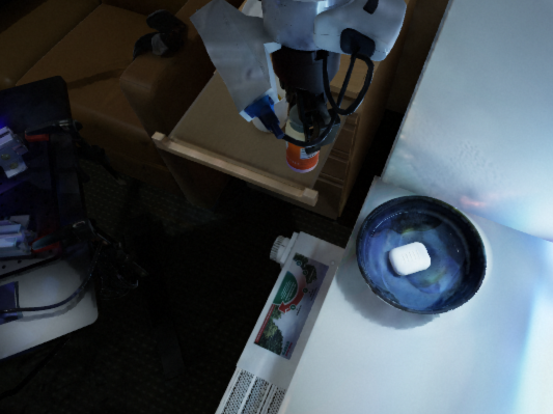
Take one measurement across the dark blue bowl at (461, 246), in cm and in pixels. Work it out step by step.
Actual size ≈ 18.9 cm
Opposite edges: (356, 255), (486, 255)
Apparent size = 486 - 356 = 130 px
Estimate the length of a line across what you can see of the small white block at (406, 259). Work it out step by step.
Actual size ≈ 6.1 cm
Opposite edges: (391, 264), (428, 253)
Apparent size = sqrt((428 - 391)^2 + (264 - 253)^2) = 39 px
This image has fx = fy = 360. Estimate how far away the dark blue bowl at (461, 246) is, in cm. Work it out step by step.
Distance = focal length * actual size / apparent size = 360 * 18.9 / 130 = 52.3 cm
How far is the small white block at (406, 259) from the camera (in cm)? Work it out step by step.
Distance = focal length * actual size / apparent size = 360 * 6.1 / 39 = 56.3 cm
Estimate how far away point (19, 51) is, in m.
1.241
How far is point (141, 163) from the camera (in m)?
1.293
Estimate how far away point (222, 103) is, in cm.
83.7
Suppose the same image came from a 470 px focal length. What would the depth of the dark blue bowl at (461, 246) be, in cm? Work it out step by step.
Distance = focal length * actual size / apparent size = 470 * 18.9 / 130 = 68.3 cm
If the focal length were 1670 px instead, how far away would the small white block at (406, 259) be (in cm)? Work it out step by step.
Distance = focal length * actual size / apparent size = 1670 * 6.1 / 39 = 261.2 cm
